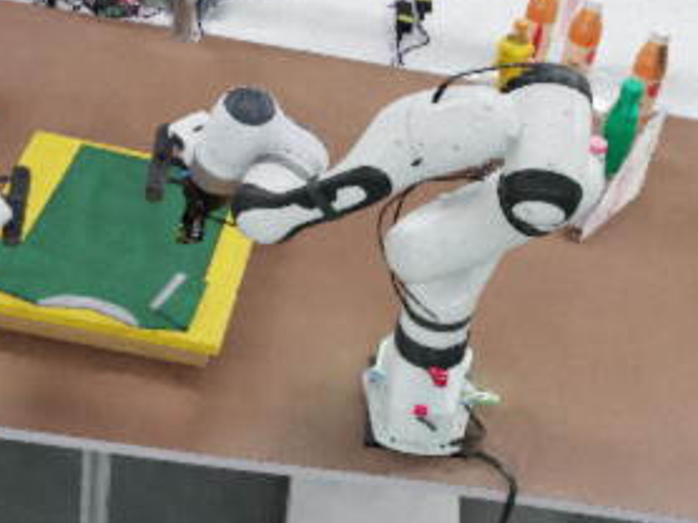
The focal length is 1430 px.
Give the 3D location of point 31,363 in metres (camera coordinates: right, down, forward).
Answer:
(-0.498, 0.161, 2.308)

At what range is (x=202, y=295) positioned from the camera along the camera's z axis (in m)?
2.37

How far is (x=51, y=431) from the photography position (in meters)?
2.21

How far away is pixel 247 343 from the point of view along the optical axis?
2411mm

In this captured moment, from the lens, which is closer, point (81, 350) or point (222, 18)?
point (81, 350)

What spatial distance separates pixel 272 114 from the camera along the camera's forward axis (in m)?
1.98

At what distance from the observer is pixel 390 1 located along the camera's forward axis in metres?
3.37

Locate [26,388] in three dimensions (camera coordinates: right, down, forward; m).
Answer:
(-0.496, 0.197, 2.265)

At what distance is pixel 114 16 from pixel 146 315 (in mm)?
1018

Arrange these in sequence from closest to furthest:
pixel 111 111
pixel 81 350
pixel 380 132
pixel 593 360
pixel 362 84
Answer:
pixel 380 132
pixel 81 350
pixel 593 360
pixel 111 111
pixel 362 84

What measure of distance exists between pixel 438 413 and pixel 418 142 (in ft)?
1.84

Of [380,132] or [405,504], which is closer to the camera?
[380,132]

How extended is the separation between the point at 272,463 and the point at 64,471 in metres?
1.00

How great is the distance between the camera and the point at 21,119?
279.4 cm

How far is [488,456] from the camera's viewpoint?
2.27 m

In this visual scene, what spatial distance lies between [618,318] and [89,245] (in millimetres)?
949

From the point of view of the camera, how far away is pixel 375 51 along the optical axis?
10.449 feet
